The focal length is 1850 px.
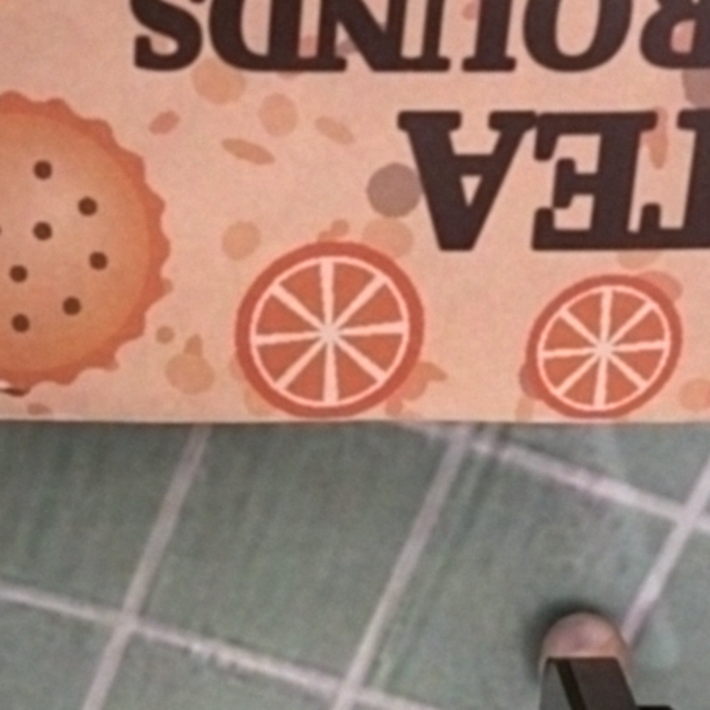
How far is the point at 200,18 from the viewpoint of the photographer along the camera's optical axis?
8.07 inches

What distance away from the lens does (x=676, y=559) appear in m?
0.294

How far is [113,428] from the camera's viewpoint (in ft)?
0.910

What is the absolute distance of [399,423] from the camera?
28.3 cm

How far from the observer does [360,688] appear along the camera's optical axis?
299 mm

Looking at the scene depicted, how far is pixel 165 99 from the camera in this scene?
208 mm

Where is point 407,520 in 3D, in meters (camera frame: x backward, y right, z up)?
(-0.289, 0.008, -0.026)

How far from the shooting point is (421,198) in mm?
214

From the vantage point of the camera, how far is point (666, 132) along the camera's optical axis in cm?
21.4

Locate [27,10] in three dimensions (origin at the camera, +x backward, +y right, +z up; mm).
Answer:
(-203, -36, 38)

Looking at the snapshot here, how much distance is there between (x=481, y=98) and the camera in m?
0.211

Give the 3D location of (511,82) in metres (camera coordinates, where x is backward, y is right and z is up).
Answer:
(-0.210, 0.017, 0.030)
